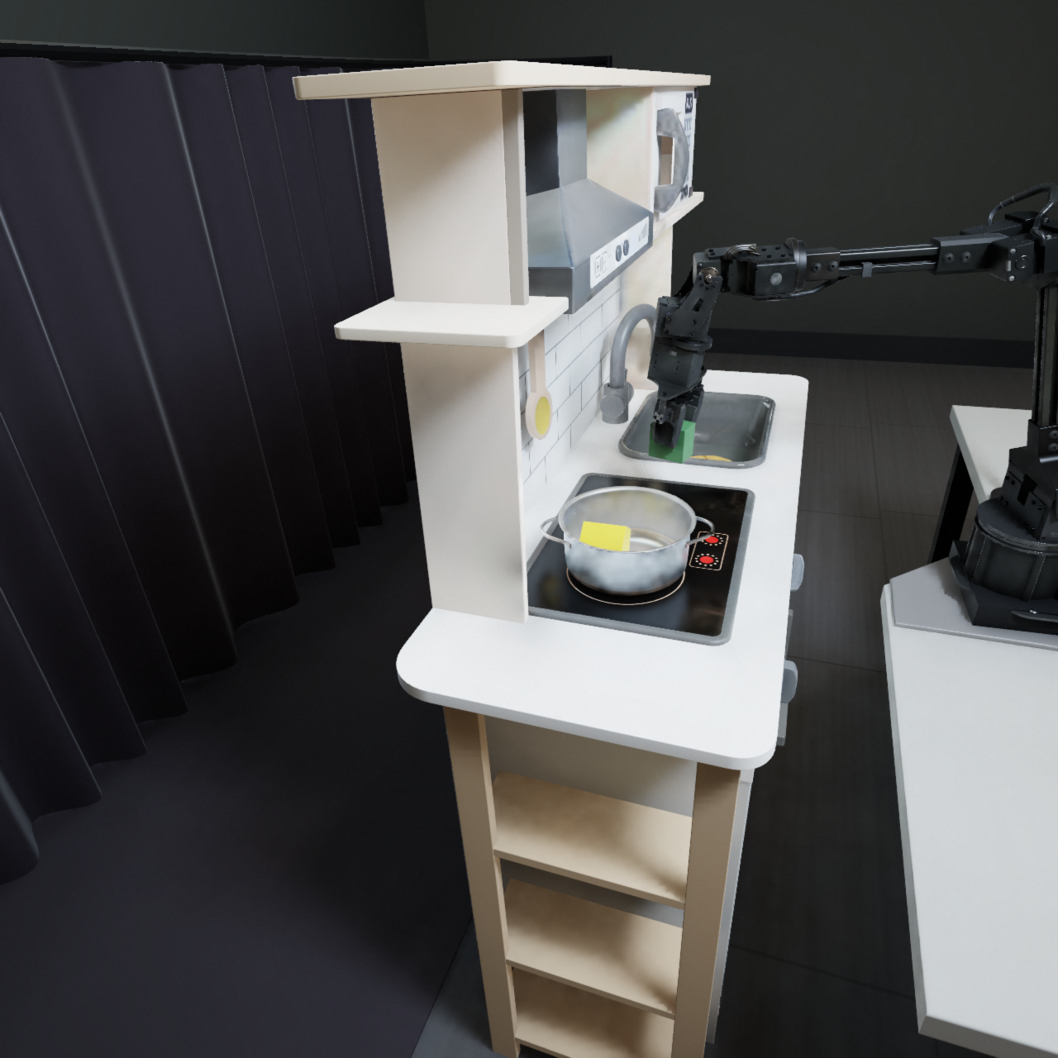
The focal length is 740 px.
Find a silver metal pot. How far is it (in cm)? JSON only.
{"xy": [651, 516], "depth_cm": 71.8}
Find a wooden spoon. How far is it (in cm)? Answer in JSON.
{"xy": [536, 399], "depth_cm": 72.2}
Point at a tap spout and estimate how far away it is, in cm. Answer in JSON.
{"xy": [621, 350], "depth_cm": 96.2}
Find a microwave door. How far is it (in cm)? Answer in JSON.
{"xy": [664, 164], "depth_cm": 83.1}
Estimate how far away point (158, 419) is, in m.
1.218
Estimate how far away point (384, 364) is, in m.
1.834
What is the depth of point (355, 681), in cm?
140.3
